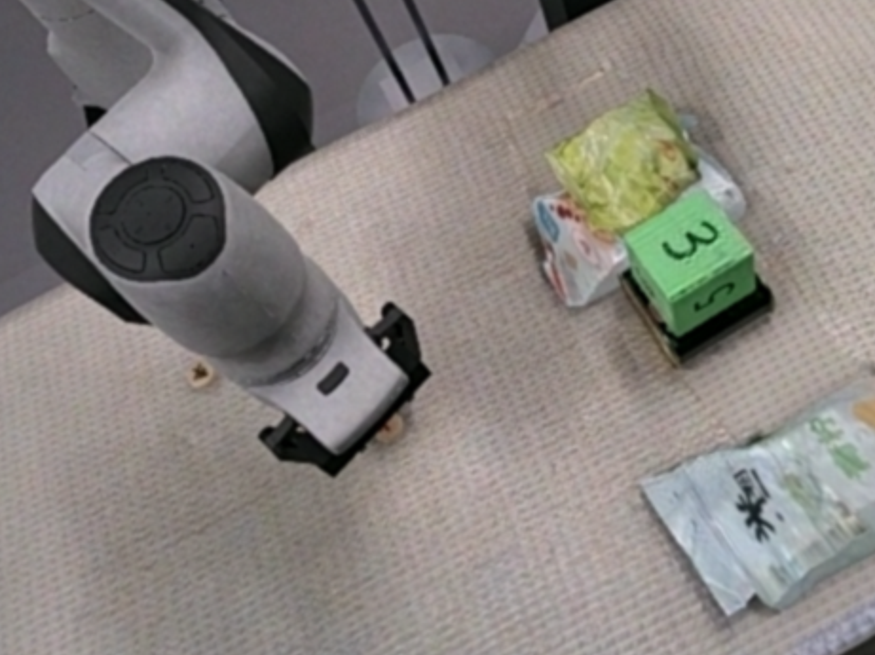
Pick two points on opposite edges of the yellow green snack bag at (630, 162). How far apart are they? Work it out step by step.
Actual size ≈ 10.7 cm
Edge pixels: (575, 200), (681, 129)
Size in pixels = √((681 - 575)² + (200 - 129)²) = 128 px
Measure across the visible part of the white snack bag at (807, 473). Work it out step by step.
Actual size ≈ 10.8 cm
Edge pixels: (779, 427), (861, 560)
Size in pixels = √((861 - 779)² + (560 - 427)²) = 156 px
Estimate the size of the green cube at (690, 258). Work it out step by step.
Actual size ≈ 9.0 cm
Edge pixels: (662, 212), (721, 309)
Size in pixels = √((721 - 662)² + (309 - 212)²) = 114 px
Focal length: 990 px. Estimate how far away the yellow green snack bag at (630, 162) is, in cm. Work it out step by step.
Distance = focal length × actual size / size in pixels = 990 × 10.7 / 128 = 82.8 cm
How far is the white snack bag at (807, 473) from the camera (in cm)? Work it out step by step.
Distance = focal length × actual size / size in pixels = 990 × 10.8 / 156 = 68.5 cm
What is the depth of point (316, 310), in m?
0.587
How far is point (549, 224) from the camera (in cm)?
83.8
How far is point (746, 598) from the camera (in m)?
0.687
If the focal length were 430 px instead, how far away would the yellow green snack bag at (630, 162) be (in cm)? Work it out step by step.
Distance = focal length × actual size / size in pixels = 430 × 10.7 / 128 = 35.9 cm
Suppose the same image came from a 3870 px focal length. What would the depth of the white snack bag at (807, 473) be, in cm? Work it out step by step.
Distance = focal length × actual size / size in pixels = 3870 × 10.8 / 156 = 267.9 cm
